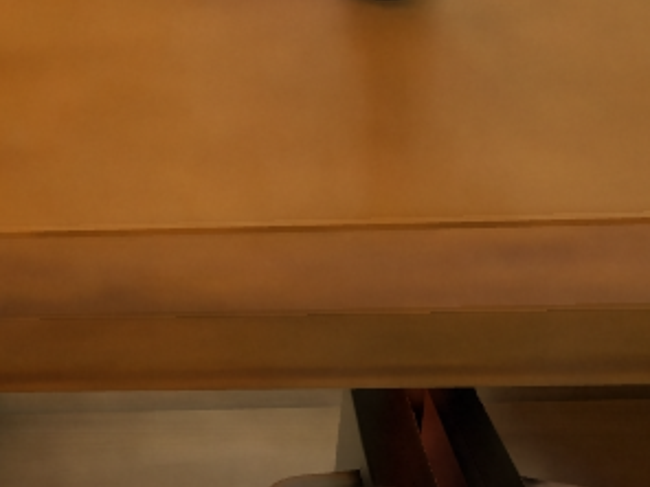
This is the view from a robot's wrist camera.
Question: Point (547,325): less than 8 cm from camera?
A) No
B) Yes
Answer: A

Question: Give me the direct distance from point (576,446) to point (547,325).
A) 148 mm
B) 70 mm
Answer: A

